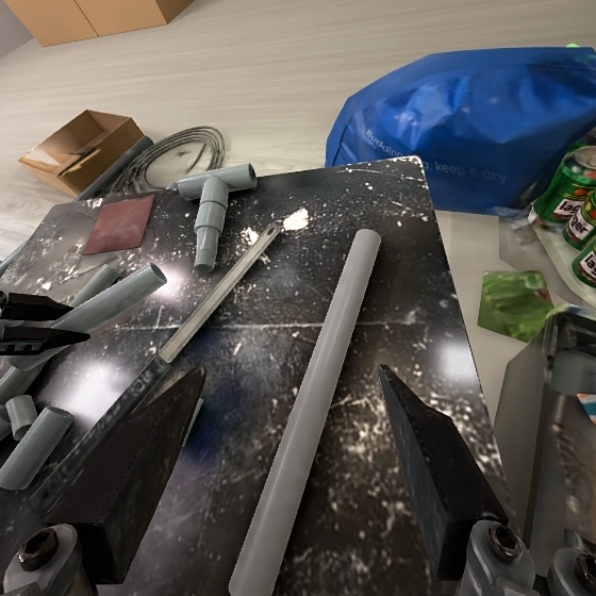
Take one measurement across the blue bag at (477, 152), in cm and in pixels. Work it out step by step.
Real span ≈ 25.2 cm
Opposite edges: (477, 49), (477, 213)
Span in pixels = 213 - 49 = 164 px
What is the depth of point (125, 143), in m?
0.980
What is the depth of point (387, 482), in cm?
20.8
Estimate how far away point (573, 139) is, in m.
0.408
